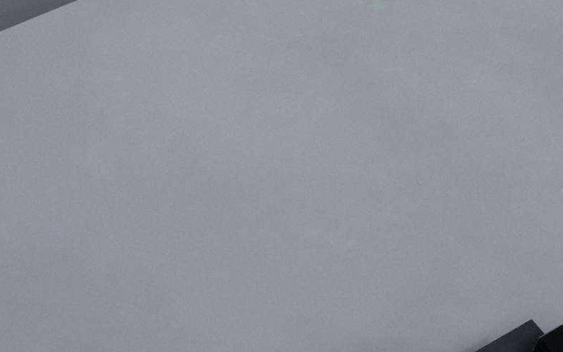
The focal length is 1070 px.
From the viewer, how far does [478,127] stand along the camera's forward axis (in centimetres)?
37.2

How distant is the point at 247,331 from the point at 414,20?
0.145 metres

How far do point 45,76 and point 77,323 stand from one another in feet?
0.338

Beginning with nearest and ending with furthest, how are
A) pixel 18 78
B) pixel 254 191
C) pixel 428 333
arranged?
pixel 428 333, pixel 254 191, pixel 18 78

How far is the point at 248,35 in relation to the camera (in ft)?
1.298

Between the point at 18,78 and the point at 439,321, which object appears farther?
the point at 18,78

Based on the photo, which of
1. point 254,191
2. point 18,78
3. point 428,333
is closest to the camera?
point 428,333

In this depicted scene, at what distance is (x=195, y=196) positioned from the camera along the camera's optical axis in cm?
35.0

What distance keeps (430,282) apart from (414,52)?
9.8 cm

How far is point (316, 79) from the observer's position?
0.383 metres

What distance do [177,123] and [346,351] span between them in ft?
0.337

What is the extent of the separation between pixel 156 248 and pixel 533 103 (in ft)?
0.467

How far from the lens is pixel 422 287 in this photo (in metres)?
0.332

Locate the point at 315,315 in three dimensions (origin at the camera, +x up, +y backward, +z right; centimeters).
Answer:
(-4.2, -32.5, 1.0)

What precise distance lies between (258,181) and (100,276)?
0.062 meters

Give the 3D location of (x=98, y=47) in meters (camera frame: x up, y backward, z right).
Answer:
(0.047, -0.390, -0.066)

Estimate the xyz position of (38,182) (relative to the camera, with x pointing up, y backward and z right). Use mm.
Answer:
(-2, -352, -80)

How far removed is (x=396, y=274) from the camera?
335 mm

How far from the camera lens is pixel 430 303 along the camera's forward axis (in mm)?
329

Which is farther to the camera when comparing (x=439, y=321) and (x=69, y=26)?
(x=69, y=26)

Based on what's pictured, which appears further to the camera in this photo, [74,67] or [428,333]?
[74,67]

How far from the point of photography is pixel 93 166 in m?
0.356

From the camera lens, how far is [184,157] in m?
0.360
